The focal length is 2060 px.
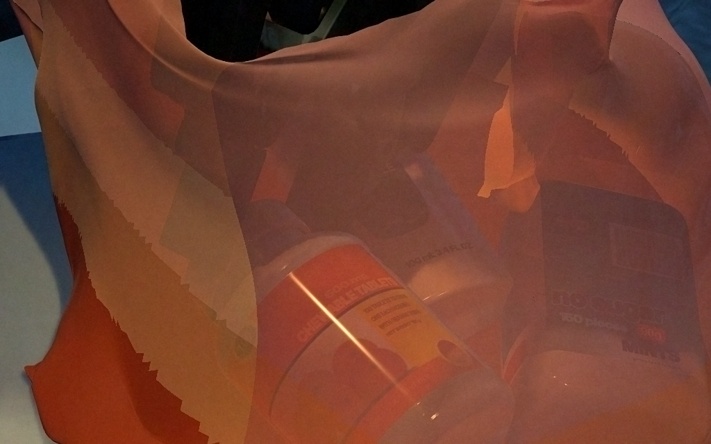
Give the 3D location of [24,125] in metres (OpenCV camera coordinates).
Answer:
(-0.357, -0.104, 2.220)

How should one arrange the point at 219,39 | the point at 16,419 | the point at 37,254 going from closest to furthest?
the point at 219,39, the point at 16,419, the point at 37,254

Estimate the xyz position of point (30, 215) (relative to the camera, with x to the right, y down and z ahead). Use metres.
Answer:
(-0.103, -0.002, 0.650)

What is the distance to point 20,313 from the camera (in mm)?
619

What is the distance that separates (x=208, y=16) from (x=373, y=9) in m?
0.067

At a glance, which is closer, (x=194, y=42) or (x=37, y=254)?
(x=194, y=42)

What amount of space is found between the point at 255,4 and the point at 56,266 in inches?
5.26

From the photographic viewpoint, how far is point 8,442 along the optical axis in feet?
1.915

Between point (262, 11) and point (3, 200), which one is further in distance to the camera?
point (3, 200)

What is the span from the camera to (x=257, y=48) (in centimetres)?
55.3

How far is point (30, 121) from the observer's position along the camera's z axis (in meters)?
2.227

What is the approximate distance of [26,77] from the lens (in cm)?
227.7

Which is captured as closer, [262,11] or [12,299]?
[262,11]

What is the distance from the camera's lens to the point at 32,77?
2279 millimetres

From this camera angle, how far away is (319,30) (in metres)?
0.572

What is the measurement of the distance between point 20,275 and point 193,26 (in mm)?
121

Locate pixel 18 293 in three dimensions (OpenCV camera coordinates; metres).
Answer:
(-0.102, 0.022, 0.625)

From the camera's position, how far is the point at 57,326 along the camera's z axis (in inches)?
24.38

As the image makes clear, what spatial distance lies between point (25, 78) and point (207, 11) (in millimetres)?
1762

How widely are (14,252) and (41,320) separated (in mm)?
29

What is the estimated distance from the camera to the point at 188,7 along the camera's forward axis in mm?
551

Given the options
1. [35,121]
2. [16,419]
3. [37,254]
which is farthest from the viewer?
[35,121]

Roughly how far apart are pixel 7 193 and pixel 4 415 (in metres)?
0.092
